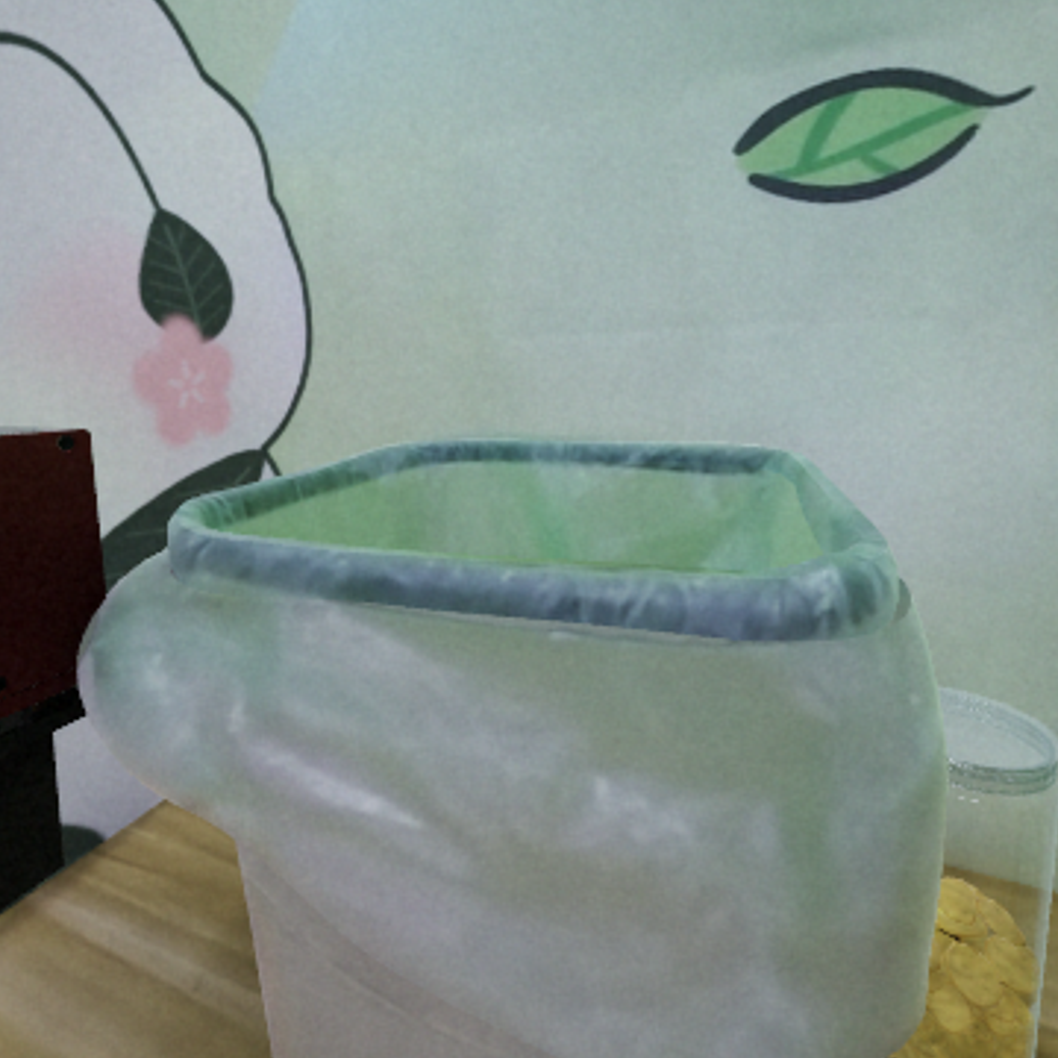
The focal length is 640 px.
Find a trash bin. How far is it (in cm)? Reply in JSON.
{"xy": [721, 730], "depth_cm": 13.1}
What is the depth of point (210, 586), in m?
0.179
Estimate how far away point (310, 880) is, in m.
0.150
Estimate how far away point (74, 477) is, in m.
0.205
